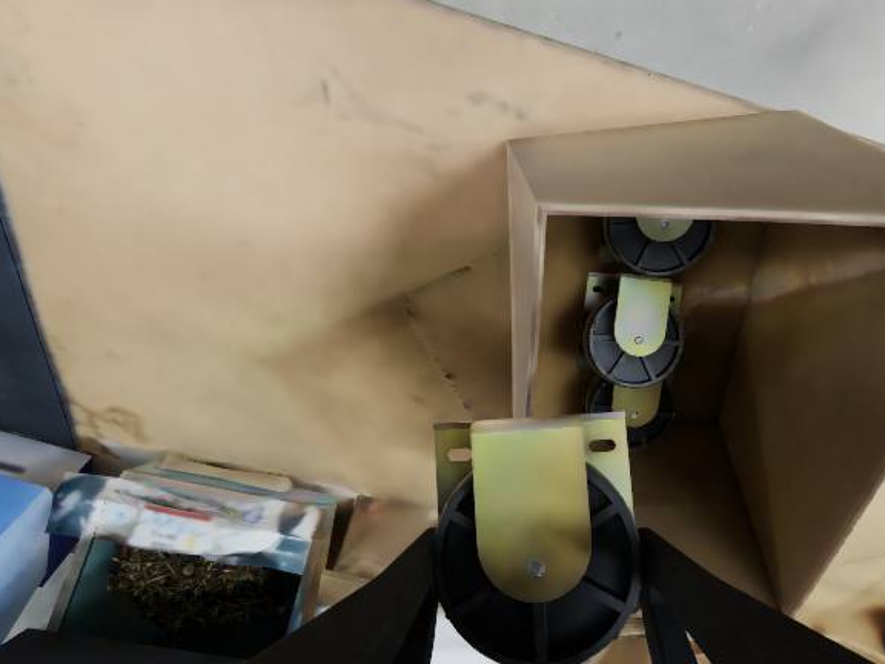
Q: How far across, left or right, is the labelled bag located at (x=269, y=547) from the jaws? Report lengths in meters. No need to be exact.
A: 0.15 meters left
Q: Could you estimate how far the labelled bag located at (x=269, y=547) is from the camera? Report lengths in meters. No need to be exact.
A: 0.32 meters
